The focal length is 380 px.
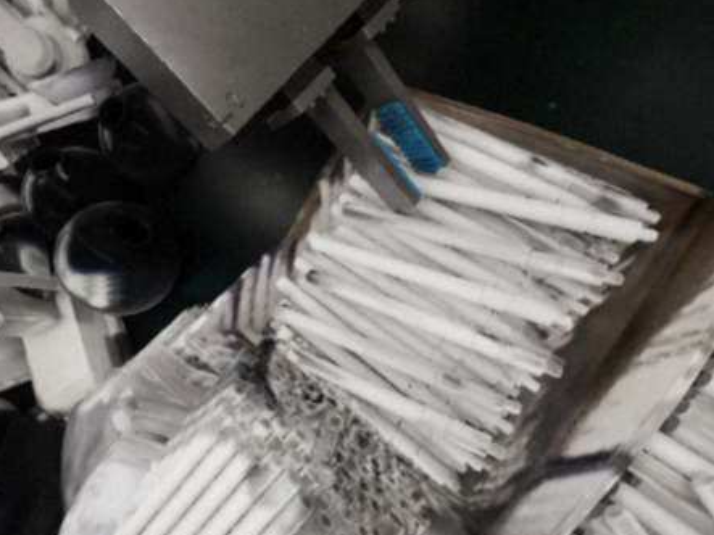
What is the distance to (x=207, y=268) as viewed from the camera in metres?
0.343

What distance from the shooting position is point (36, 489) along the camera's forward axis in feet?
1.007

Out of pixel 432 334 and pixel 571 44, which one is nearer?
pixel 432 334

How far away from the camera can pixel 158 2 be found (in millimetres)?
130

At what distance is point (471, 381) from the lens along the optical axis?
8.63 inches

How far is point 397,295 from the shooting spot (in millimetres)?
245

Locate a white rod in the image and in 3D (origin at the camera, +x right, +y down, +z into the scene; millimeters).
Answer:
(531, 208), at (91, -32, 223)

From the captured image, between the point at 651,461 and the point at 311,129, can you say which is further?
the point at 311,129

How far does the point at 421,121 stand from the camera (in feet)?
0.706

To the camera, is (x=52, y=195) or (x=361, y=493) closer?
(x=361, y=493)

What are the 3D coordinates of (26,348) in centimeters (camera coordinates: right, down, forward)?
(-31.9, 7.8, 32.5)

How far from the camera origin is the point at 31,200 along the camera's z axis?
0.292 meters

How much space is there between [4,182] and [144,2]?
0.350m

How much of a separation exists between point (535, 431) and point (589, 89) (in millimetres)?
234

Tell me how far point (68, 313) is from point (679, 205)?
0.452 meters

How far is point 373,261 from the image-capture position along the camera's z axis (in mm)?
241

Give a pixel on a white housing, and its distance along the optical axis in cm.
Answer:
[58, 376], 31.0 cm

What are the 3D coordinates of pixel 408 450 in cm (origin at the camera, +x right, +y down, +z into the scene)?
(2.7, 10.6, 23.1)

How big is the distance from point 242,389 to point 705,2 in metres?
0.383
